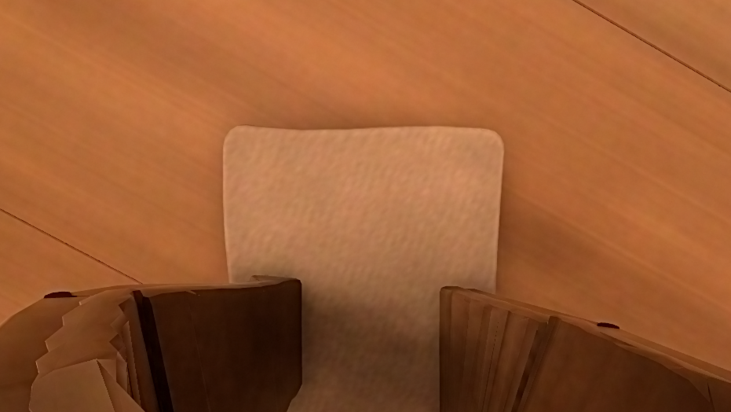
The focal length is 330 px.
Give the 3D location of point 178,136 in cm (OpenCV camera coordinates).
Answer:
(-6.6, -2.4, 11.9)

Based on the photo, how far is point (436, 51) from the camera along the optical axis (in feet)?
0.38

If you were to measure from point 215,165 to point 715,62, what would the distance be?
0.584 feet

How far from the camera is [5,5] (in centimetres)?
11.5

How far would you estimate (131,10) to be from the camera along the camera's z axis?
0.378ft

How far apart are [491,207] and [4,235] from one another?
0.553ft

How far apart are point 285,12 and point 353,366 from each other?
115 mm

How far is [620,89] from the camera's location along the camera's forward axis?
0.386 ft

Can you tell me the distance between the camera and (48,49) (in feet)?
0.38

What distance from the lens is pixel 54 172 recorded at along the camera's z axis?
120mm

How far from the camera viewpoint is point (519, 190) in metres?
0.12

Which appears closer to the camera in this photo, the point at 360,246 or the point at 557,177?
the point at 360,246

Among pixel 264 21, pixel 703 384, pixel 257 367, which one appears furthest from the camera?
pixel 264 21

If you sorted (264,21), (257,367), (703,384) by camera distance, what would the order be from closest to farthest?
(703,384)
(257,367)
(264,21)

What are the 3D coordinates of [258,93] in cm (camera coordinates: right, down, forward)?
(-3.7, -3.9, 11.8)

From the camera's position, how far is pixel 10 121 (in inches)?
4.65

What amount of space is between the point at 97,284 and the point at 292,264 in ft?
0.29

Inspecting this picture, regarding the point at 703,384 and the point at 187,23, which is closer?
the point at 703,384

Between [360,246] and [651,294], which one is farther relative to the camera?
[651,294]

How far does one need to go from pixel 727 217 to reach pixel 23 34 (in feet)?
0.84

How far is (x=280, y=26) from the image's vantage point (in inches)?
4.56

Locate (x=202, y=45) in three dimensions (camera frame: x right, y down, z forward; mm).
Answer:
(-56, -55, 116)

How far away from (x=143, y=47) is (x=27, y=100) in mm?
45
